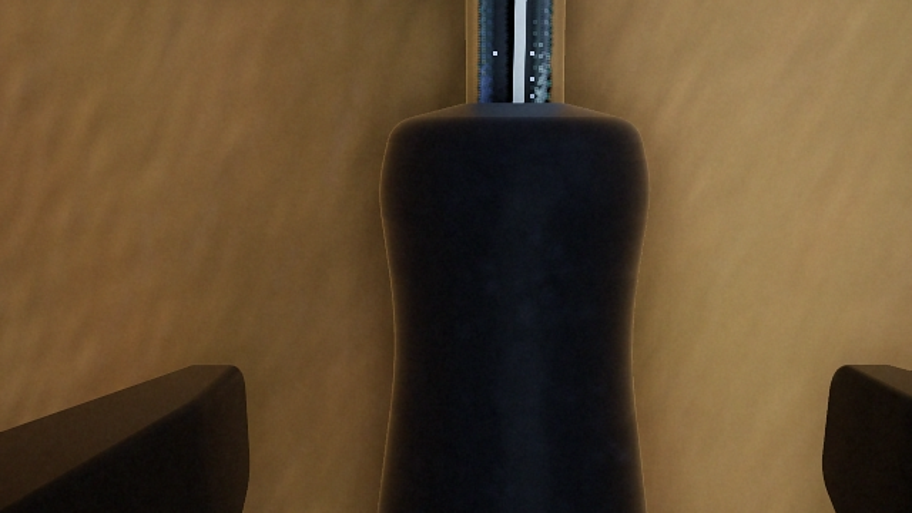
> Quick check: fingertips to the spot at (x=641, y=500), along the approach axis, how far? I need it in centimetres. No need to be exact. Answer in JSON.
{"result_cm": 1}
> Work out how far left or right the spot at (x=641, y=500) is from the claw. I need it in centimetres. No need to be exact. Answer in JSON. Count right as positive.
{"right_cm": 1}
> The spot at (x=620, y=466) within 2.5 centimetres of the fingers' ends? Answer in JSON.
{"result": true}
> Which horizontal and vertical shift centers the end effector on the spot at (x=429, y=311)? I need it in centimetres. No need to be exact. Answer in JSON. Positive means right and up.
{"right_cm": -1, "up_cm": 1}
